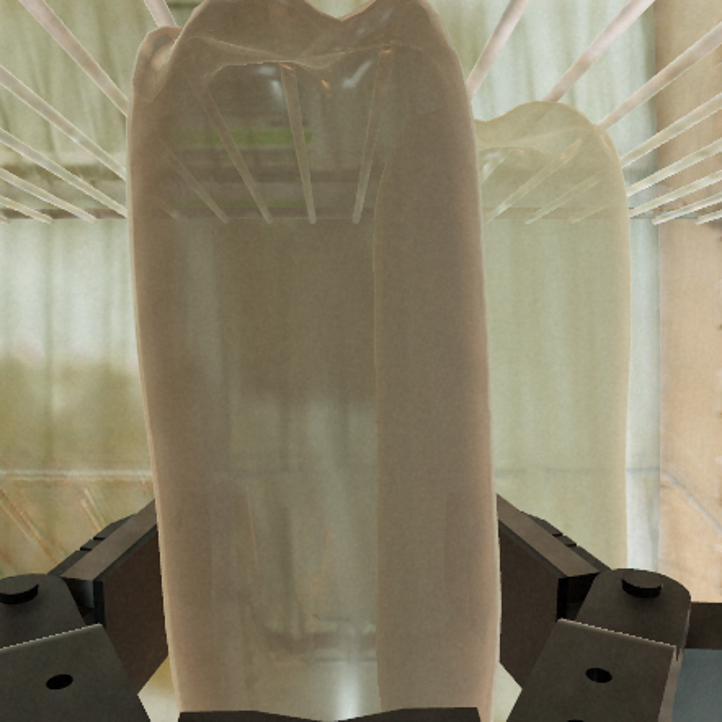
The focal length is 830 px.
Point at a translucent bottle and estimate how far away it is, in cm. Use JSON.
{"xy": [337, 209], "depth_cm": 9.8}
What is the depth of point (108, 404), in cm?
46.0
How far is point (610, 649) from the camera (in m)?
0.085
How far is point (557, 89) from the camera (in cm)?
19.5
